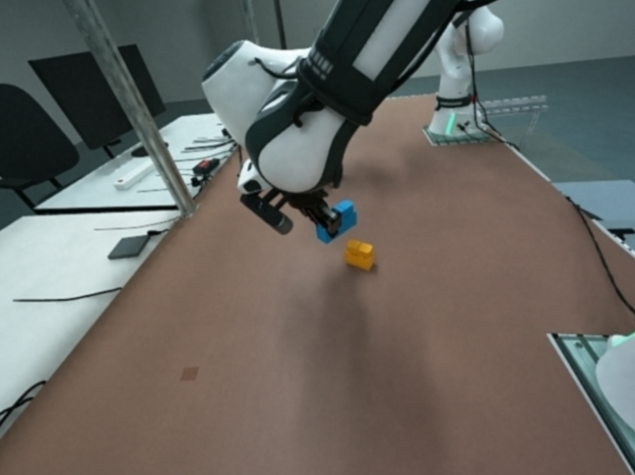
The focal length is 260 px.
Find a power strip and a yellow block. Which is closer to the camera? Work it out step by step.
Power strip: pixel (147, 168), depth ≈ 120.0 cm
Yellow block: pixel (358, 252), depth ≈ 59.3 cm
Compare the depths: 59.3 < 120.0
Closer: yellow block
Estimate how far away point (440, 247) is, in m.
0.64
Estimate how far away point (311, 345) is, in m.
0.49
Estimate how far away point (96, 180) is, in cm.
122.8
